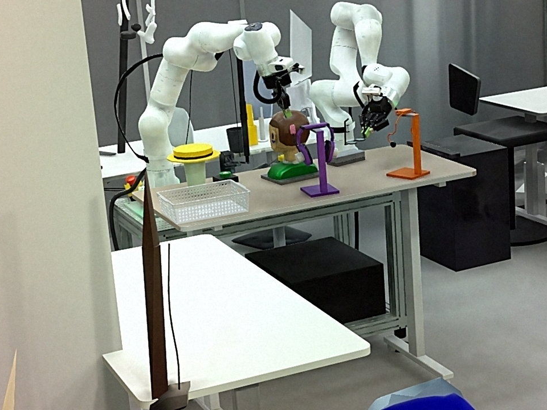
The distance from the camera to the white basket at (178,214) is 420cm.
Along the camera's viewing axis, the purple stand at (311,190) is 446cm out.
The depth of the hat at (184,155) is 451cm.
The grey case at (355,155) is at a depth of 487cm.
Of the two, pixel (141,330) and the orange stand at (411,174), the one nearest the camera is pixel (141,330).
